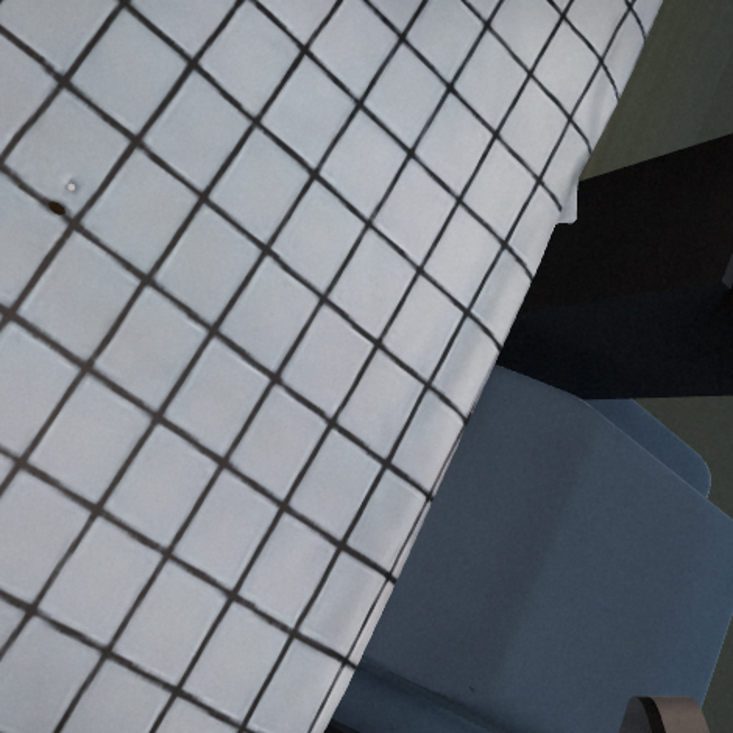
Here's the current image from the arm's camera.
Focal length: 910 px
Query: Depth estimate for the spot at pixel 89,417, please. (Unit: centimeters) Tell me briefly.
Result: I'd say 38.2 cm.
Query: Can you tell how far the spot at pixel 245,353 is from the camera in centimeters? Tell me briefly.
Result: Roughly 42.1 cm.
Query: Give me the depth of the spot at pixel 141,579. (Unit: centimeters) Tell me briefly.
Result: Maybe 39.0 cm.
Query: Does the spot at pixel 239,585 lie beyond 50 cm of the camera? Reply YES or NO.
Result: NO.
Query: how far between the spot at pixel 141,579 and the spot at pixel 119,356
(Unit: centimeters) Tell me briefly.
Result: My estimate is 9.7 cm.
